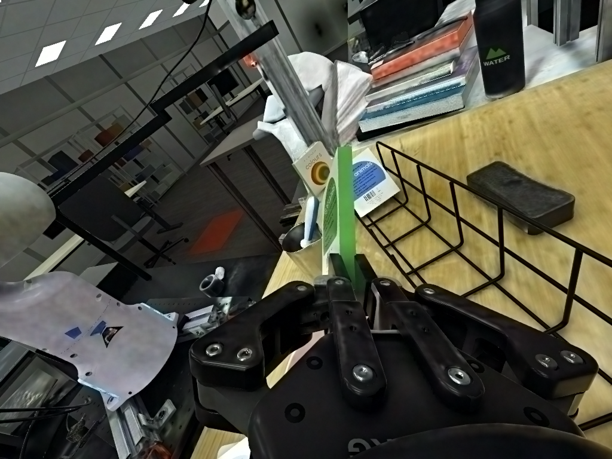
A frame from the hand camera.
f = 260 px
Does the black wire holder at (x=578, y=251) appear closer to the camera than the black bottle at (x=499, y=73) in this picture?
yes
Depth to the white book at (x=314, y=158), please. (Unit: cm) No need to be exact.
That's 63 cm.
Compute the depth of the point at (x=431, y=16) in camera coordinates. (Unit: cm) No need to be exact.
It's 95 cm away.
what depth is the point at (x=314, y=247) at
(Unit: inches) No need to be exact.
I'd say 16 in.
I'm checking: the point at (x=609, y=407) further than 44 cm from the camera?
no
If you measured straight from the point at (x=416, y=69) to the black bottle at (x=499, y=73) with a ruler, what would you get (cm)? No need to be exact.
I get 20 cm.
